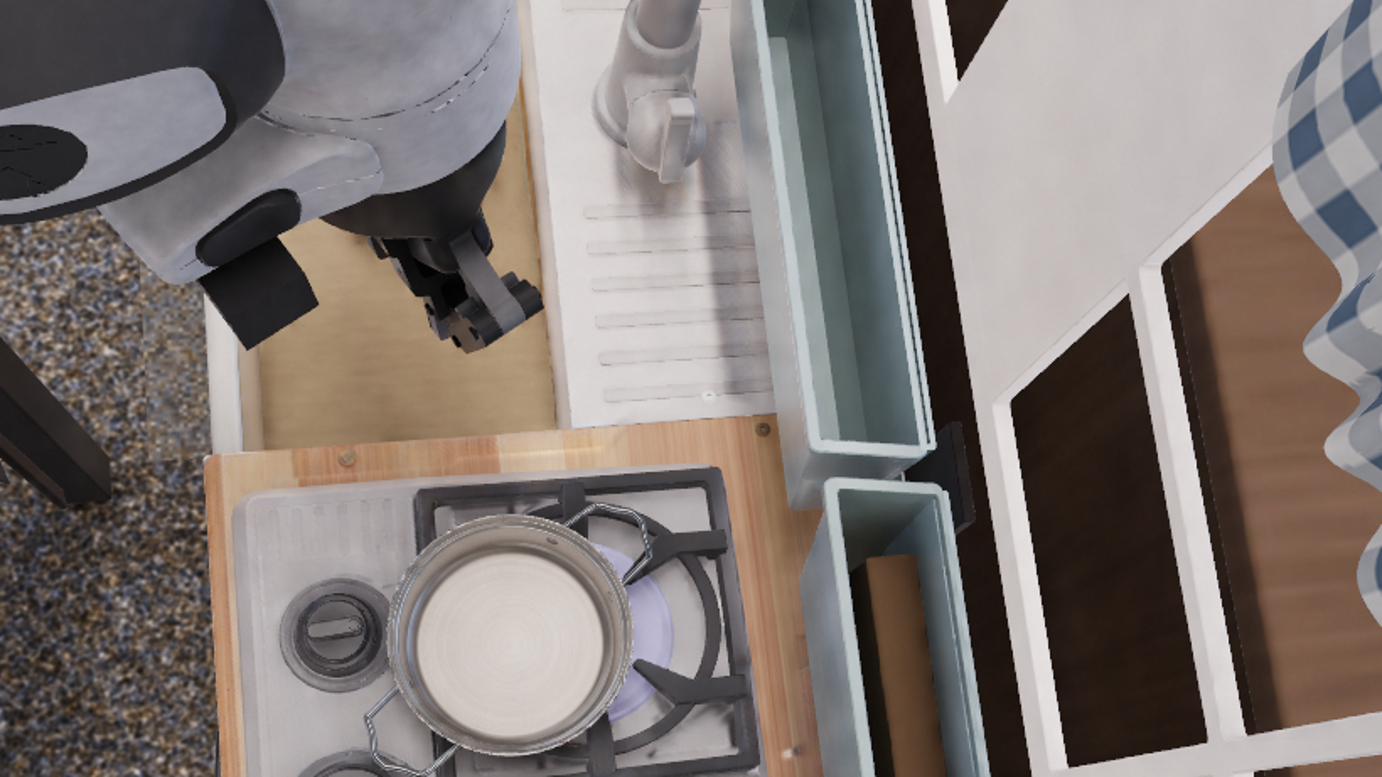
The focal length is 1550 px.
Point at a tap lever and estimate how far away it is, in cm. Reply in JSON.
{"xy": [668, 145], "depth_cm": 67.0}
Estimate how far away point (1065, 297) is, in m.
0.431
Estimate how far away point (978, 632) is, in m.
0.971
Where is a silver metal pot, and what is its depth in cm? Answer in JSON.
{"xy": [496, 617], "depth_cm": 65.5}
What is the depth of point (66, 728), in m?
1.139
